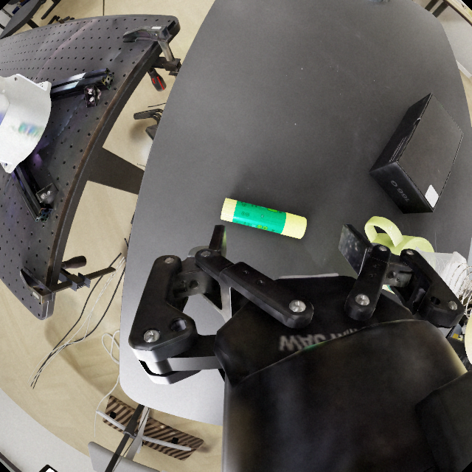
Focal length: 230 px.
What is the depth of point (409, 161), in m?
0.236
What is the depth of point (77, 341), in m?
1.119
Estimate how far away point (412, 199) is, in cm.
26.3
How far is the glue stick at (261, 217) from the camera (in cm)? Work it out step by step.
Real span ≈ 8.4 cm
Opposite edges: (222, 208), (285, 223)
Span in the image = √((285 - 222)² + (223 - 208)²) = 65 px
Depth = focal length · real span / span in the image = 230 · 8.4 / 65 = 29.7 cm
